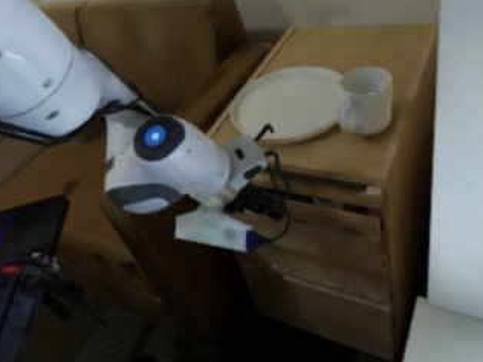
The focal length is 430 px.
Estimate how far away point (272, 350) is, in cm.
127.5
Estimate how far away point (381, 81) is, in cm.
78.5
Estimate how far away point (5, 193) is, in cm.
145.9
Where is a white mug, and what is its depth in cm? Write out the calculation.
Pixel: (367, 110)
Endpoints: (365, 67), (365, 134)
Span in the image = 134 − 67 = 67 px
Actual span ≈ 12.5 cm
Depth = focal length × actual span ÷ span in the image = 430 × 12.5 ÷ 67 = 80.2 cm
